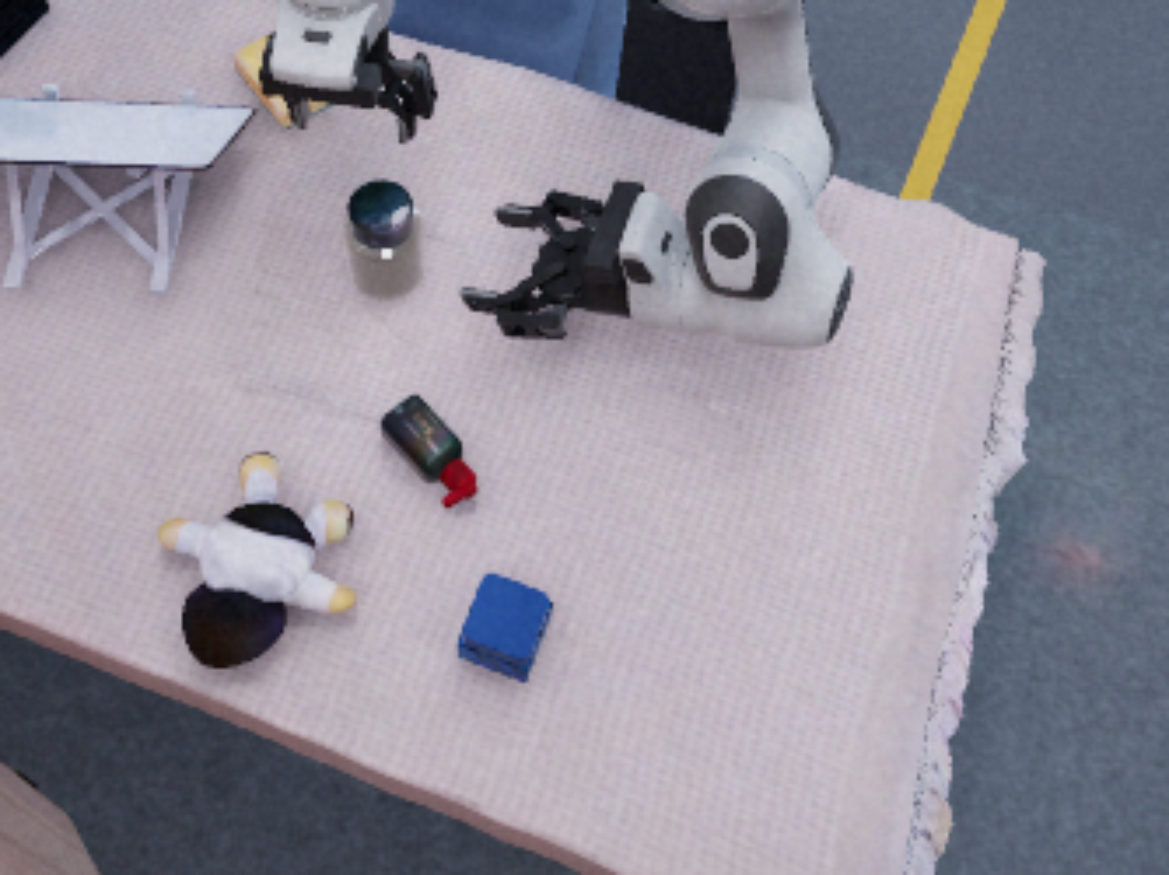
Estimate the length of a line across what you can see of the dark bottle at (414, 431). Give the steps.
Real size ~ 7.1 cm
Edges: (392, 409), (447, 465)
Size in pixels = sqrt((447 - 392)**2 + (465 - 409)**2) = 78 px
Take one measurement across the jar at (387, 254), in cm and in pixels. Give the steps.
Real size ~ 7.1 cm
Edges: (346, 259), (423, 251)
Size in pixels = sqrt((423 - 346)**2 + (259 - 251)**2) = 77 px
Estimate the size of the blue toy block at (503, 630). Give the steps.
Real size ~ 7.5 cm
Edges: (489, 668), (522, 584)
Size in pixels = sqrt((522 - 489)**2 + (668 - 584)**2) = 90 px
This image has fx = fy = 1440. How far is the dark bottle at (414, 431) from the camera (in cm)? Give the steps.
Distance from the camera = focal length * real size / size in pixels = 1440 * 7.1 / 78 = 131.1 cm
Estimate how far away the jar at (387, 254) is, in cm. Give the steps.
Distance from the camera = focal length * real size / size in pixels = 1440 * 7.1 / 77 = 132.8 cm
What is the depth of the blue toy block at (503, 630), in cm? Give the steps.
Distance from the camera = focal length * real size / size in pixels = 1440 * 7.5 / 90 = 120.0 cm
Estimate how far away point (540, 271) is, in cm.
128.0
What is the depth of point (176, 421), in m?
1.312
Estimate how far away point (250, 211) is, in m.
1.435
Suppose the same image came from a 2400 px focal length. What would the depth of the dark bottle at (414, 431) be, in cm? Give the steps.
Distance from the camera = focal length * real size / size in pixels = 2400 * 7.1 / 78 = 218.5 cm
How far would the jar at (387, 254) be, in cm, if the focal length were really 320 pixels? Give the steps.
Distance from the camera = focal length * real size / size in pixels = 320 * 7.1 / 77 = 29.5 cm
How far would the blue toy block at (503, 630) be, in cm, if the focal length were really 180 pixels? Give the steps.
Distance from the camera = focal length * real size / size in pixels = 180 * 7.5 / 90 = 15.0 cm
